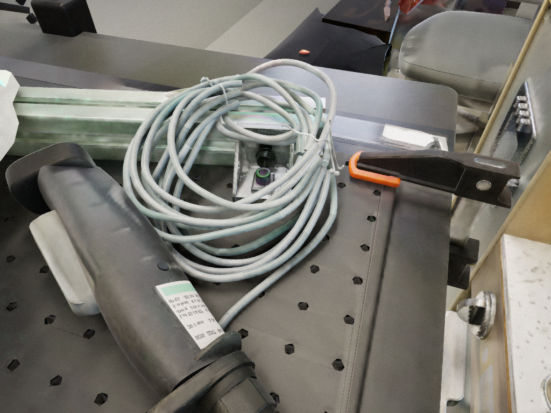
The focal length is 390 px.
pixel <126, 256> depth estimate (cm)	19
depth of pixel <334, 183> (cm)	25
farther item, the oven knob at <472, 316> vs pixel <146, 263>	oven knob at <472, 316>
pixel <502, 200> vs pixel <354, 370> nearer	pixel <354, 370>
